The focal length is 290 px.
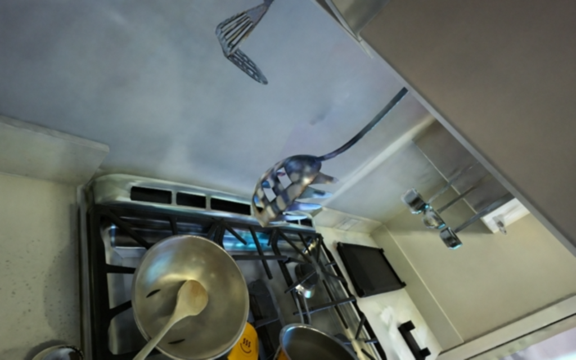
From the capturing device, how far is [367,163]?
3.306 ft

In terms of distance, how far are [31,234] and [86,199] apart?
9.8 cm

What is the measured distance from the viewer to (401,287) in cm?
141.5

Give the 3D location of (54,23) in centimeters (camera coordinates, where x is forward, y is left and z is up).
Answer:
(36.5, 29.5, 19.8)

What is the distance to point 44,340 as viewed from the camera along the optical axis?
37.5 cm

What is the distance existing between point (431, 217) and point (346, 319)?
426 millimetres

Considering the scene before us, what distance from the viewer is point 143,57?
0.438 meters

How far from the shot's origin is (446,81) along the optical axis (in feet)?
0.354

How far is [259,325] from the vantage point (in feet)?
1.929

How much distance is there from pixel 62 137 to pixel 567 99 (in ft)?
1.929

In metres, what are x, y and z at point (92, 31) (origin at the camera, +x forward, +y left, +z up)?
(0.388, 0.263, 0.199)

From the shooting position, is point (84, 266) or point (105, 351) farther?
point (84, 266)

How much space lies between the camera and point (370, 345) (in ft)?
2.915

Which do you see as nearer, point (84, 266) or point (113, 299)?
point (84, 266)

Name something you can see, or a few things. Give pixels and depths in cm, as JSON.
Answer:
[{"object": "pasta server", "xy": [299, 171], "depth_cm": 24.9}, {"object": "hanging slotted utensil", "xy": [228, 51], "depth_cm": 33.5}, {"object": "black stove grate", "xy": [247, 226], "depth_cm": 78.0}, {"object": "black stove grates", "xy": [101, 337], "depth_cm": 38.8}, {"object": "saucepan", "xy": [312, 341], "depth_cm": 59.7}, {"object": "spoon", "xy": [197, 297], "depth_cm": 49.7}]

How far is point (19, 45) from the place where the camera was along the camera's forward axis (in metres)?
0.367

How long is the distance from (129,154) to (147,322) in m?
0.312

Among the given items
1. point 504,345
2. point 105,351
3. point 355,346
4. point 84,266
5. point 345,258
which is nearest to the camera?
point 105,351
